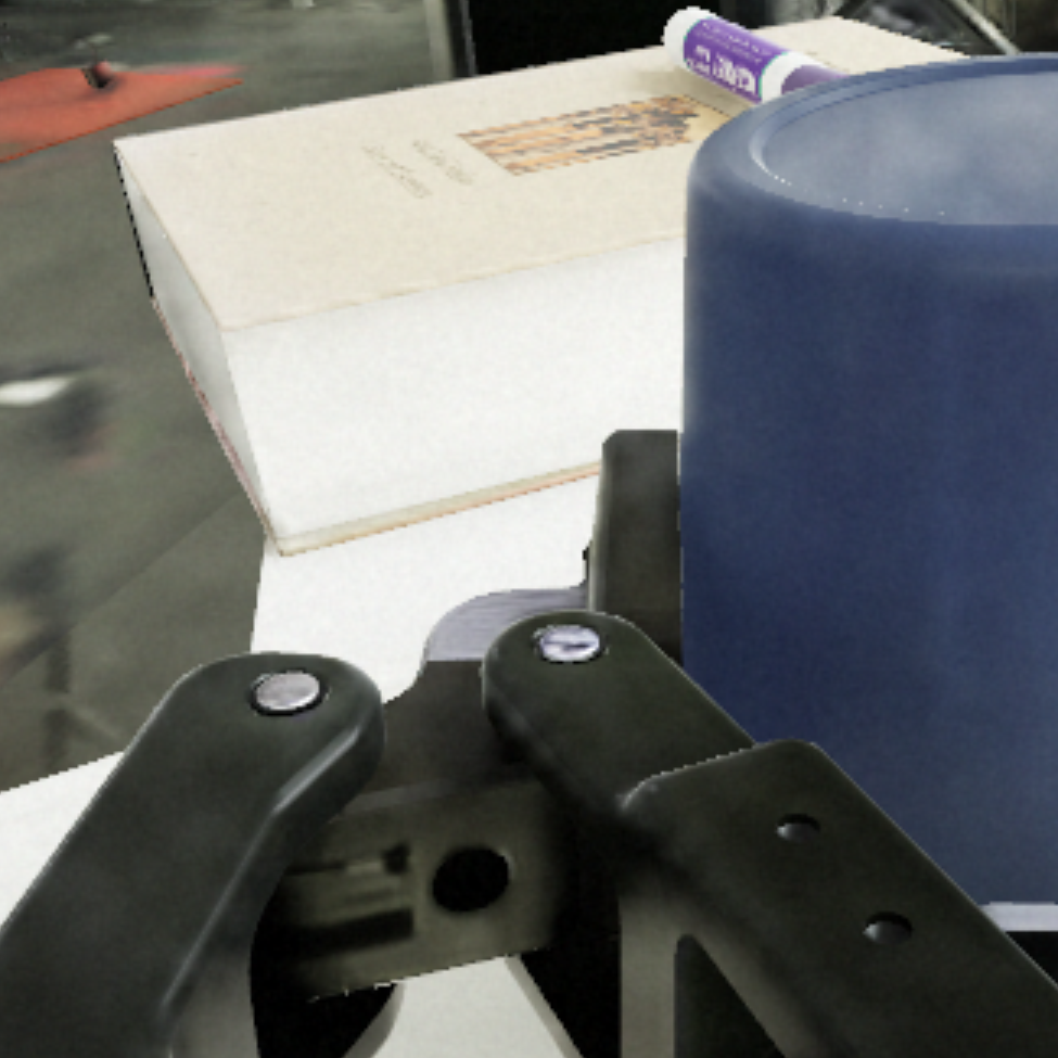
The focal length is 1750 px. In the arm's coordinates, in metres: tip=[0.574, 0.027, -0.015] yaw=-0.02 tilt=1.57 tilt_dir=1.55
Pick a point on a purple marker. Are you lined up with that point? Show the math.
Purple marker: at (724, 60)
Where the gripper would land if it went straight down: (1018, 934)
Offset right in the picture ~ -0.030 m
Offset up in the picture ~ 0.337 m
Picture right, in the arm's axes = (cos(yaw), sin(yaw)) = (cos(-0.02), sin(-0.02)) = (1.000, -0.020)
Picture up, in the arm's axes = (-sin(yaw), cos(yaw)) = (0.020, 1.000)
Move = offset right * picture right + offset up * picture up = -0.030 * (1.000, -0.020) + 0.337 * (0.020, 1.000) = (-0.023, 0.338) m
New position = tip + move = (0.574, 0.027) + (-0.023, 0.338) = (0.551, 0.365) m
Length of the move = sqrt((-0.023)**2 + 0.338**2) = 0.339 m
Lined up (within 0.02 m)? 0.339 >= 0.02, so no
